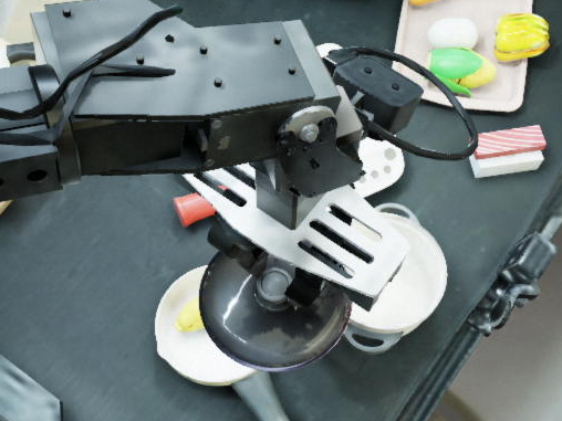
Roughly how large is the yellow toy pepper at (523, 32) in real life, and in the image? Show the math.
Actual size ≈ 5.5 cm
Edge pixels: (497, 32), (547, 32)
Size in pixels = 547 - 497 = 50 px
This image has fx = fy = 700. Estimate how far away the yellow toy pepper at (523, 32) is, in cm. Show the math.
Depth = focal length × actual size / size in pixels = 700 × 5.5 / 50 = 77.0 cm
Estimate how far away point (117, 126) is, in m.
0.266
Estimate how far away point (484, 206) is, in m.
0.741
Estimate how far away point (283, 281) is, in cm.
51.4
